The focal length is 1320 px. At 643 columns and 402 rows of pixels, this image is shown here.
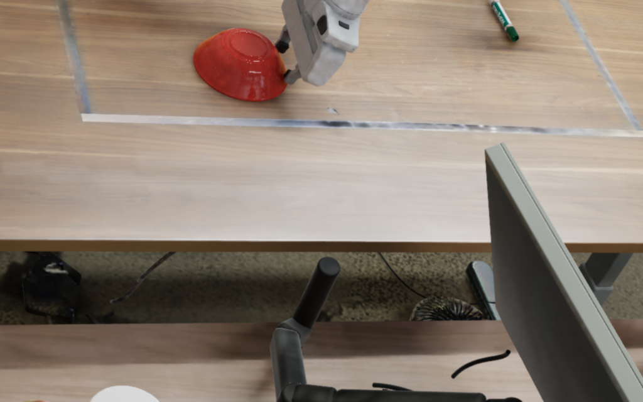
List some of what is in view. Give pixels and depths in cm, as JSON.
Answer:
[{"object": "red bowl", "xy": [234, 70], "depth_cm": 215.3}]

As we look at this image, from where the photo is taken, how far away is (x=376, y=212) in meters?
2.07

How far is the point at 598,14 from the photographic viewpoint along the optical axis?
2.70 metres

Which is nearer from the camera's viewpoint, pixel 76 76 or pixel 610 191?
pixel 76 76

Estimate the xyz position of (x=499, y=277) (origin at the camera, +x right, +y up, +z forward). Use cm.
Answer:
(25.4, -11.0, 188.6)

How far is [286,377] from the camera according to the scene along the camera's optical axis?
70.31 inches

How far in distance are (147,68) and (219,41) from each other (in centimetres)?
12.6

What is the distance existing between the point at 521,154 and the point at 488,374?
1.305 ft

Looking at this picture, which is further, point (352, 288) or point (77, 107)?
point (352, 288)

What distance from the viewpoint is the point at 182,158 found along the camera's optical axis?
2.02m

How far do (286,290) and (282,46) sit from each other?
101.6 cm

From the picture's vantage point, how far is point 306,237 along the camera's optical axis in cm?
198.3

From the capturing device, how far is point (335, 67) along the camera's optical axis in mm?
2132

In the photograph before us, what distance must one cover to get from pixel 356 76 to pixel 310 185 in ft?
1.04

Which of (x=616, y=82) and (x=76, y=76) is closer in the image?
(x=76, y=76)

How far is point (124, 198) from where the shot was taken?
192.7cm

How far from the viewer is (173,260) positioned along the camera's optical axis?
10.183 feet

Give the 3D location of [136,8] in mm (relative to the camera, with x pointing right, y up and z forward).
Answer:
(-315, 328, 2255)
